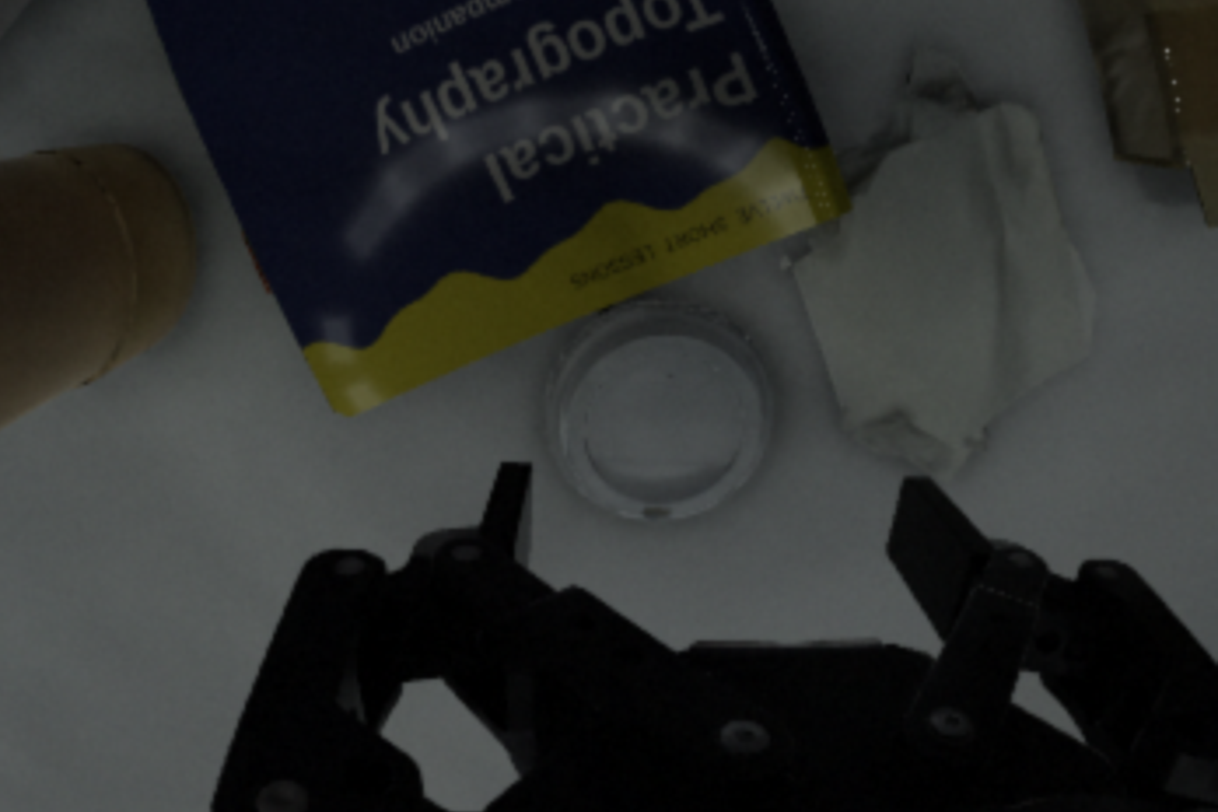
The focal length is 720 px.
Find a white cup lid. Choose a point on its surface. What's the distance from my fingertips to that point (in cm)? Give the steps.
Where the fingertips would meet: at (712, 483), depth ≈ 17.2 cm
White cup lid: at (621, 393), depth ≈ 26.2 cm
Forward = object depth - fingertip depth = 26.2 - 17.2 = 9.0 cm
Right of the fingertips ≈ -2.0 cm
Down from the fingertips ≈ -2.5 cm
Total distance = √(forward² + right² + down²) = √(9.0² + (-2.0)² + (-2.5)²) = 9.6 cm
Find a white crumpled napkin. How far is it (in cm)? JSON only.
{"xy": [943, 264], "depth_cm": 24.7}
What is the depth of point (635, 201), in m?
0.212
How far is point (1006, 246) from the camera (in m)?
0.250
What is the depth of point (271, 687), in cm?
7.8
